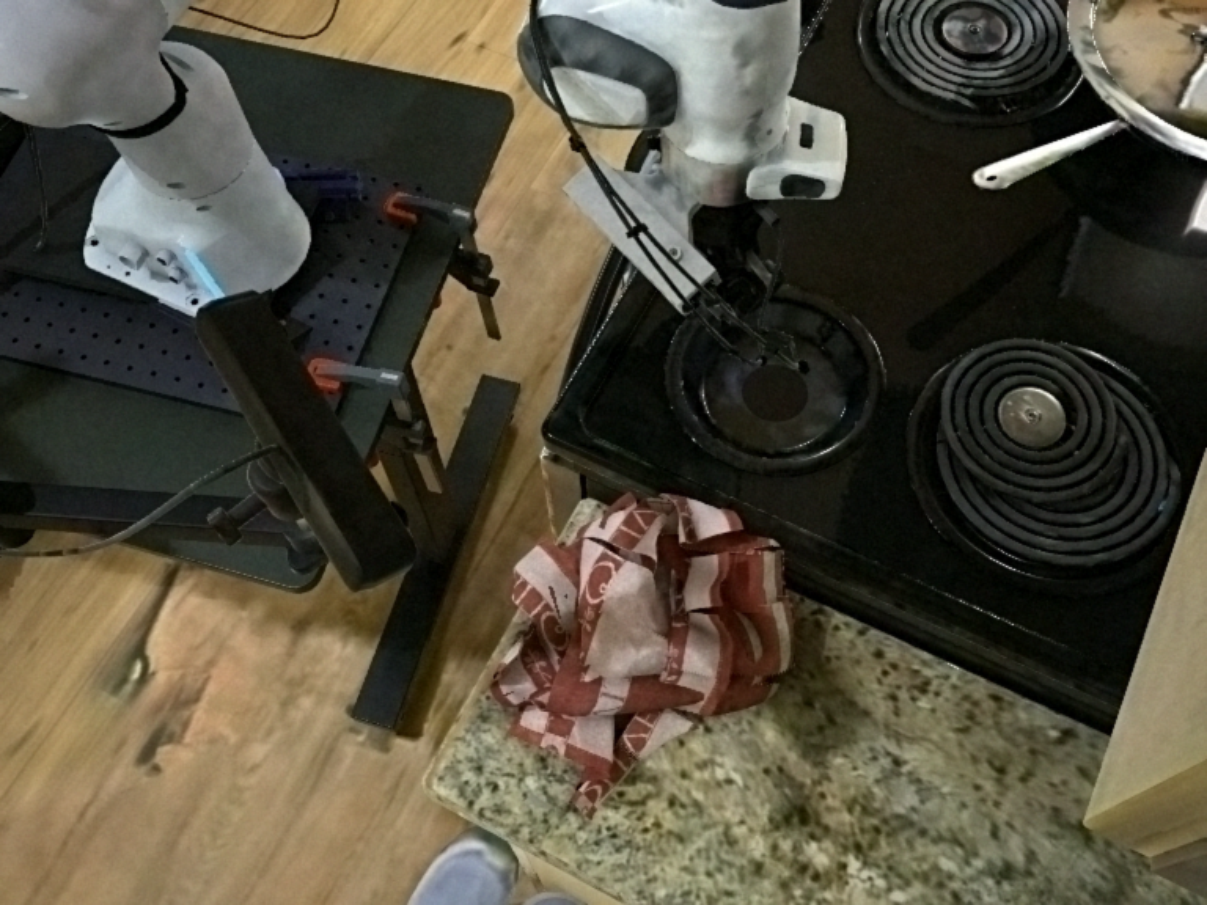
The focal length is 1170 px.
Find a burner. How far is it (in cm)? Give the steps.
Location: (1041, 426)
Edge pixels: (948, 377), (1118, 466)
Span in the image = √((1118 − 948)² + (466 − 377)²) = 192 px
Real span ≈ 14.8 cm
Distance = focal length × real span ÷ span in the image = 1170 × 14.8 ÷ 192 = 90.2 cm
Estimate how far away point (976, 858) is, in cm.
86.8
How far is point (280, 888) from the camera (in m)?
1.680
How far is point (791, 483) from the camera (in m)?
0.945
